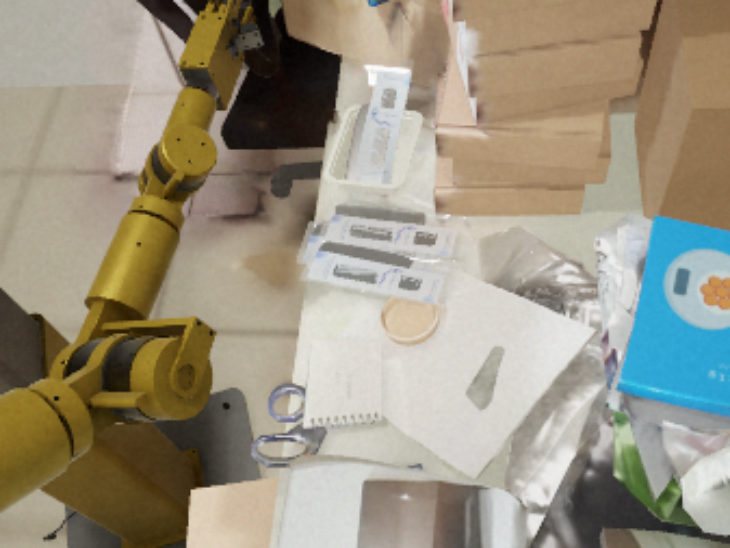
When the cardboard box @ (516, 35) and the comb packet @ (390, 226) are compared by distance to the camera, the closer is the cardboard box.
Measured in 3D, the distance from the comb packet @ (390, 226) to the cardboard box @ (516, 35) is 362 mm.
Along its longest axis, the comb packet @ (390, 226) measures 217 mm.
